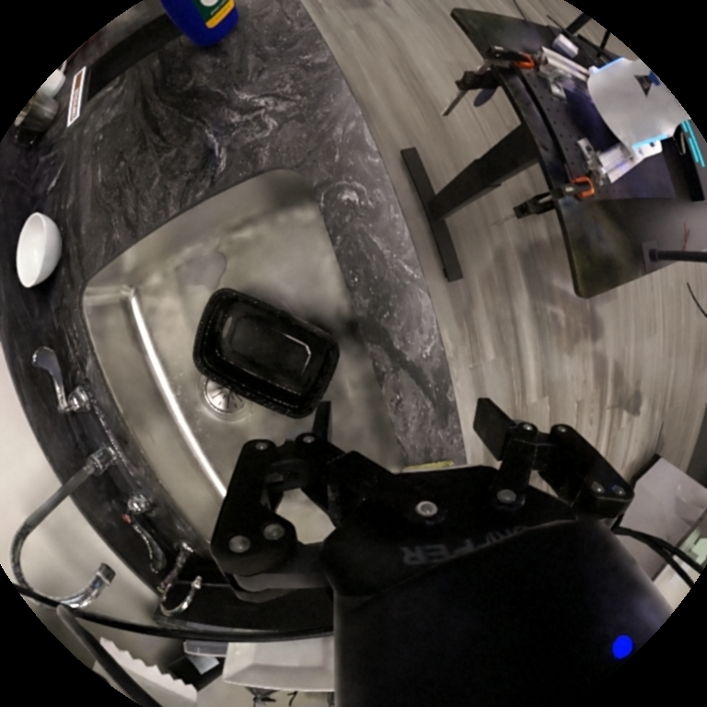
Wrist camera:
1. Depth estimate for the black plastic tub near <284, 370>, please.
46.5 cm
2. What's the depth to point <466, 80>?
30.7 cm
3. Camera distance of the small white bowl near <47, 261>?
22.6 cm
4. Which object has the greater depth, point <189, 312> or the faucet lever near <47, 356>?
point <189, 312>
